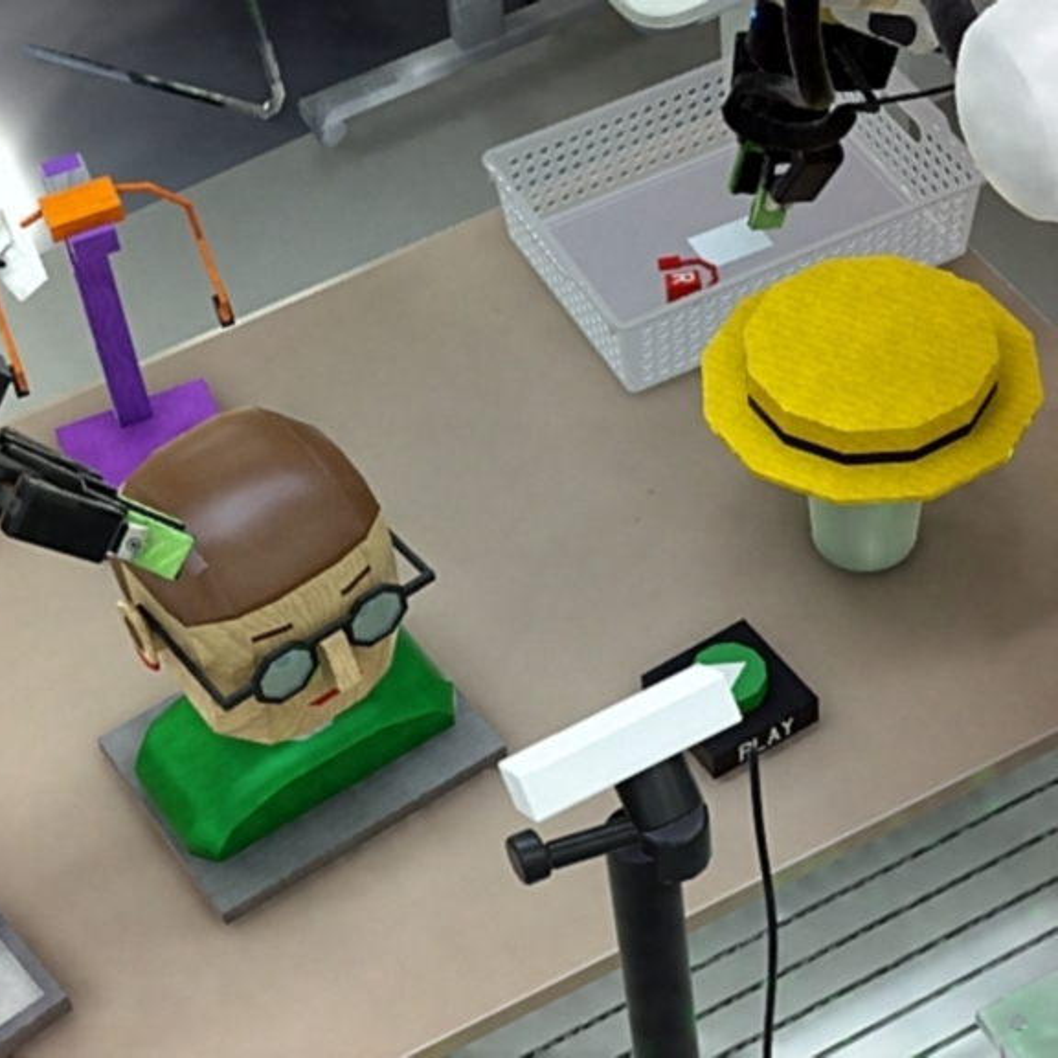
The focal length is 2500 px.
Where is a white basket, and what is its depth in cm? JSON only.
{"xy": [586, 232], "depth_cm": 181.7}
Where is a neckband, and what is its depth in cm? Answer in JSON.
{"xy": [98, 201], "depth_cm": 152.5}
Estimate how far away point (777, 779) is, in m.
1.483
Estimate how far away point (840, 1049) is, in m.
1.520
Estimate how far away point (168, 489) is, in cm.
134.6
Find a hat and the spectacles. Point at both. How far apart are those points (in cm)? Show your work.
Hat: pixel (794, 388), depth ≈ 145.0 cm
Spectacles: pixel (368, 614), depth ≈ 136.0 cm
Gap across the image ≈ 27.9 cm
Depth gap = 145.0 - 136.0 = 9.0 cm
Total distance = √(gap across the image² + depth gap²) = √(27.9² + 9.0²) = 29.3 cm
